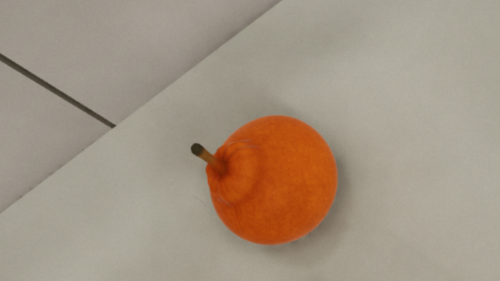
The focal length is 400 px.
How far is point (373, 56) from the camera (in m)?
0.291
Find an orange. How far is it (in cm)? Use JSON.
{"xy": [255, 186], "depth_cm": 21.9}
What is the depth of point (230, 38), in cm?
35.8
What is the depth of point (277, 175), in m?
0.220
